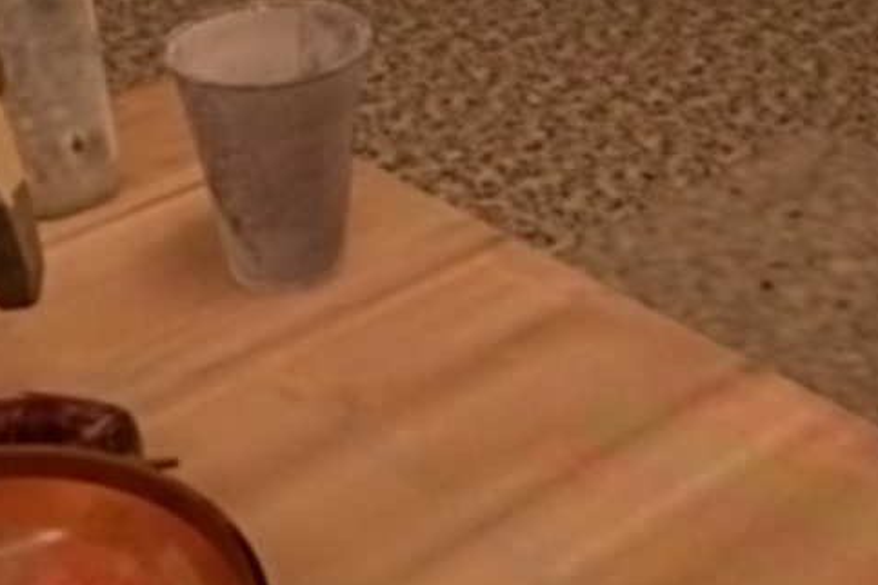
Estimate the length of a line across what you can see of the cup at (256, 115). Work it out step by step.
True size ≈ 13.7 cm
Endpoints: (236, 278), (271, 0)
Size in pixels = √((271 − 236)² + (278 − 0)²) = 280 px
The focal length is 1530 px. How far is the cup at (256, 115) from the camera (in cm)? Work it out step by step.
Depth = focal length × true size / size in pixels = 1530 × 13.7 / 280 = 74.9 cm
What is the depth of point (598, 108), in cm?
190.1
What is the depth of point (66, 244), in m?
0.808
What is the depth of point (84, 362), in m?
0.711
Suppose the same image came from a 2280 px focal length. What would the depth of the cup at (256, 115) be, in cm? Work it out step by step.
Depth = focal length × true size / size in pixels = 2280 × 13.7 / 280 = 111.6 cm
